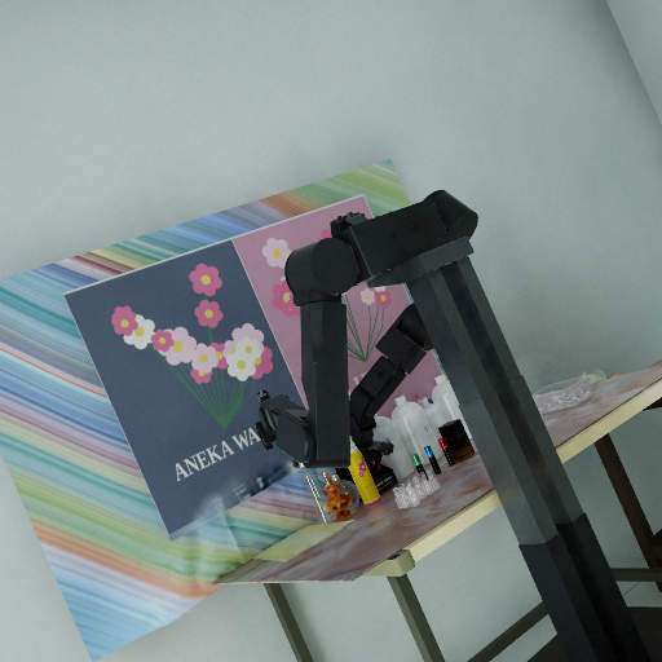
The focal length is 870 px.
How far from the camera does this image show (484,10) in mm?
3227

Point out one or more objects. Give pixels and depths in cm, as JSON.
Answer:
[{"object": "yellow spray bottle", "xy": [363, 488], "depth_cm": 227.6}, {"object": "orange glass perfume bottle", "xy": [338, 501], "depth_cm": 225.5}, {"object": "yellow paper sheets", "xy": [312, 534], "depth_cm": 222.9}]

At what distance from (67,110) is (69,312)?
552mm

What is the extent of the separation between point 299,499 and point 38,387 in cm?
75.5

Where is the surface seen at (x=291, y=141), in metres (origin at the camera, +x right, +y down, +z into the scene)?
(-0.120, -0.576, 2.647)

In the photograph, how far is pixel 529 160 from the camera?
316.4cm

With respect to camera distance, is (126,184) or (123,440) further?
(126,184)

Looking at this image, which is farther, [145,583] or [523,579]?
[523,579]

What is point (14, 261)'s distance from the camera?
84.33 inches

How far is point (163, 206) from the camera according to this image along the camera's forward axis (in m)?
2.381

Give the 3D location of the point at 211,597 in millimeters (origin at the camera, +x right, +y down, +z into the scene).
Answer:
(-302, 673, 2197)

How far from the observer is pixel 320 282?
178.1 cm

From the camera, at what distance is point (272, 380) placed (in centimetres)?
242.4

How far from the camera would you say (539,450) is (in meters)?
1.853

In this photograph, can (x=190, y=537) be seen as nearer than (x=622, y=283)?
Yes

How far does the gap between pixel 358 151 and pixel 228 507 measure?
3.932ft

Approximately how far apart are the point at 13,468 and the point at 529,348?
1705 mm

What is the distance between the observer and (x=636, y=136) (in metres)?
3.518
